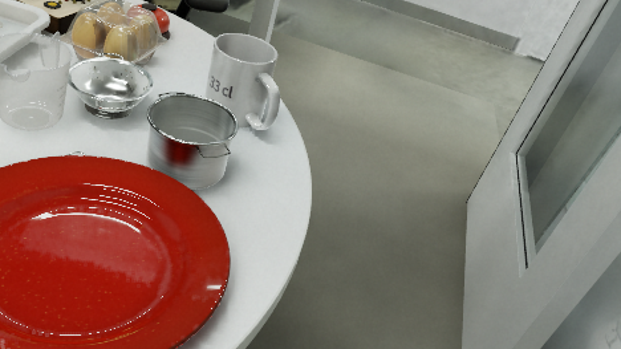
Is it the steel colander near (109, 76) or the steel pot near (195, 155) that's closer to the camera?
The steel pot
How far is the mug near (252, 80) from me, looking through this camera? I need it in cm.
70.5 centimeters
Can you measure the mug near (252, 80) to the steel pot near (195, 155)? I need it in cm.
15.4 centimeters
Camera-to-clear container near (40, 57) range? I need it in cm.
64.5 centimeters
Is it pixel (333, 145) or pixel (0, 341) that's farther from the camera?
Pixel (333, 145)
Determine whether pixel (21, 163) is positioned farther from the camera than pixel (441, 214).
Nope
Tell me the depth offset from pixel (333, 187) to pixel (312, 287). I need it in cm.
-38.3 centimeters
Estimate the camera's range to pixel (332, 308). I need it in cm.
152.4 centimeters
